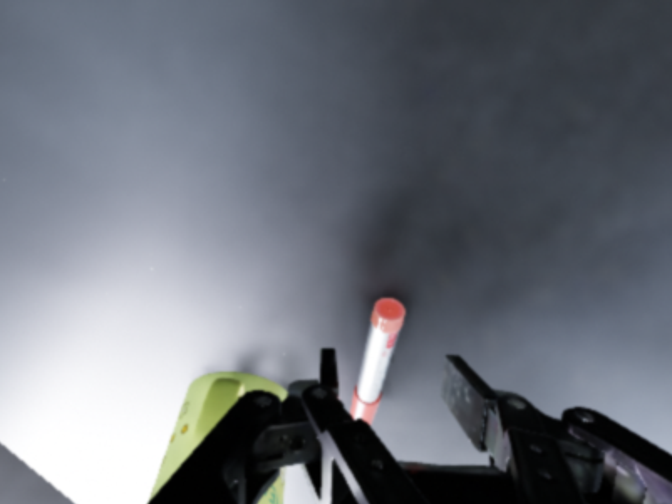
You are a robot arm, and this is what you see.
Estimate the distance from the camera to the marker located at (379, 334). Report lengths in m. Roughly is fine.
=> 0.18 m
Estimate the distance from the camera to the spot at pixel (91, 66). Report lengths in m. Roughly is fine.
=> 0.11 m
Estimate the distance from the camera to the spot at pixel (423, 476). Report lengths in m. Roughly is fine.
=> 0.08 m
Estimate the distance from the camera to the spot at pixel (325, 389). Report lengths in m. Roughly is fine.
=> 0.11 m
Estimate the distance from the camera to the spot at pixel (106, 491). Report lengths in m. Roughly is fine.
=> 0.48 m
